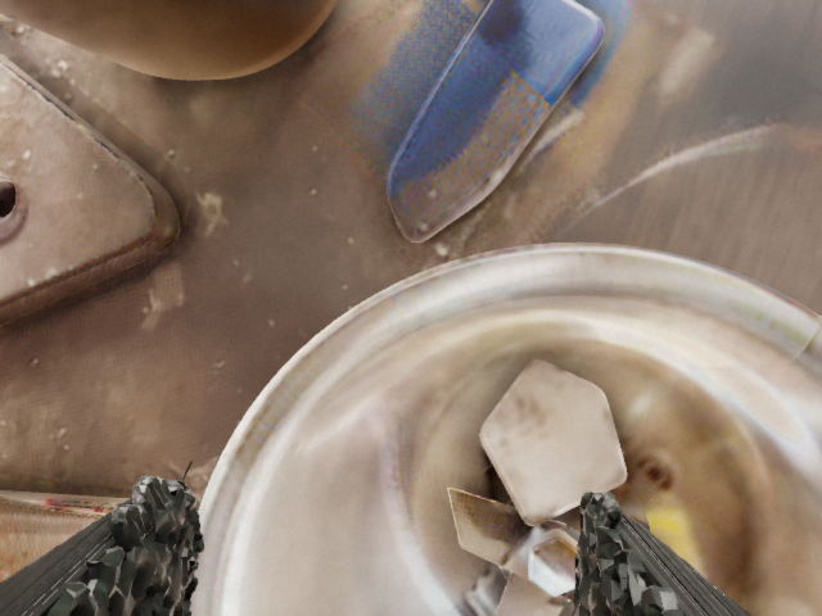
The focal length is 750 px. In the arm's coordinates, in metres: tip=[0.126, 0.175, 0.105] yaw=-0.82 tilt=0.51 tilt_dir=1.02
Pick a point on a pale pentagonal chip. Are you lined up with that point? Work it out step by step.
Pale pentagonal chip: at (543, 462)
Going straight down, the gripper lands at: (448, 425)
Gap right in the image ≈ 0.024 m
Gap up in the image ≈ -0.006 m
Image right, in the arm's axes = (cos(yaw), sin(yaw)) = (cos(-0.82), sin(-0.82)) = (0.682, -0.731)
Image up, in the arm's axes = (-sin(yaw), cos(yaw)) = (0.731, 0.682)
Move = gap right * image right + gap up * image up = 0.024 * (0.682, -0.731) + (-0.006) * (0.731, 0.682) = (0.012, -0.022) m
Goal = tip + move = (0.126, 0.175) + (0.012, -0.022) = (0.138, 0.153) m
Length of the move = sqrt(0.012^2 + (-0.022)^2) = 0.025 m
Lined up (within 0.02 m)? 0.025 >= 0.02, so no
